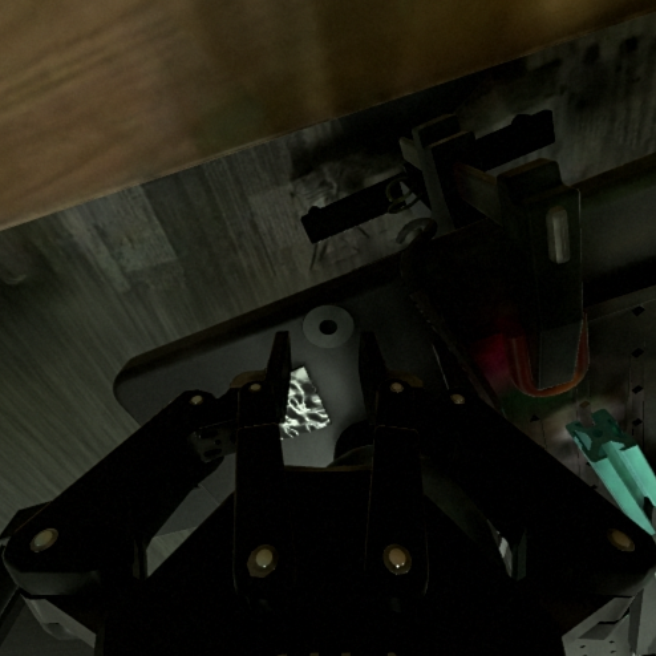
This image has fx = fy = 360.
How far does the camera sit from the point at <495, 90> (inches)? 30.3in.
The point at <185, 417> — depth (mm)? 109mm.
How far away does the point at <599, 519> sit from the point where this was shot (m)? 0.083m.
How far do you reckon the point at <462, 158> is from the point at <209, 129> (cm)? 14.1cm.
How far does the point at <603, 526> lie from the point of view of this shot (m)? 0.082m.
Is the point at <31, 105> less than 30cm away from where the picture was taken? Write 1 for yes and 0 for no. 1
